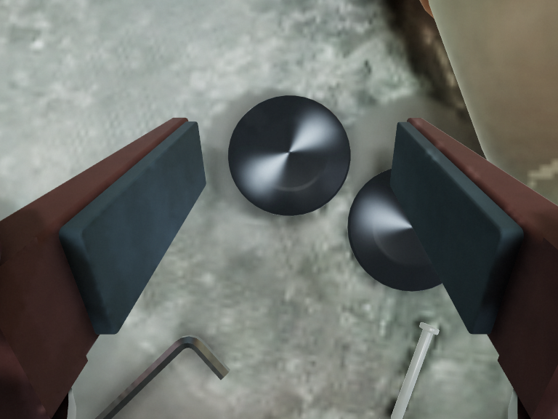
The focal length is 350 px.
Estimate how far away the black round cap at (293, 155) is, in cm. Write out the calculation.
Actual size ≈ 4.6 cm
Endpoints: (228, 155), (350, 155)
Apparent size = 350 − 228 = 122 px
Depth = focal length × actual size / apparent size = 350 × 4.6 / 122 = 13.2 cm
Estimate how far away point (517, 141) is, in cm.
9.0
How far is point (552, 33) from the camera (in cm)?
7.0
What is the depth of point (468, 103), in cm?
10.9
